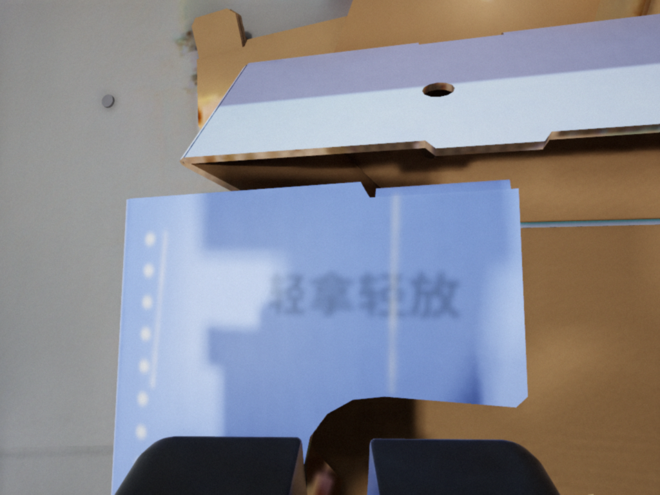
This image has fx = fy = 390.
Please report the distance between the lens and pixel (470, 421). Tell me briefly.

In camera coordinates, pixel (470, 421) has a depth of 19.7 cm.

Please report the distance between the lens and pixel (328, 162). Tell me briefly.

In camera coordinates, pixel (328, 162) has a depth of 19.5 cm.

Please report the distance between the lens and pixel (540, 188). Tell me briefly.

In camera coordinates, pixel (540, 188) has a depth of 19.4 cm.

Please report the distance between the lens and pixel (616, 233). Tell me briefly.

In camera coordinates, pixel (616, 233) has a depth of 19.2 cm.

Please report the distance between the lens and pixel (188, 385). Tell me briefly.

In camera coordinates, pixel (188, 385) has a depth of 12.9 cm.

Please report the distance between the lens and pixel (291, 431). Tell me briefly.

In camera coordinates, pixel (291, 431) has a depth of 11.8 cm.

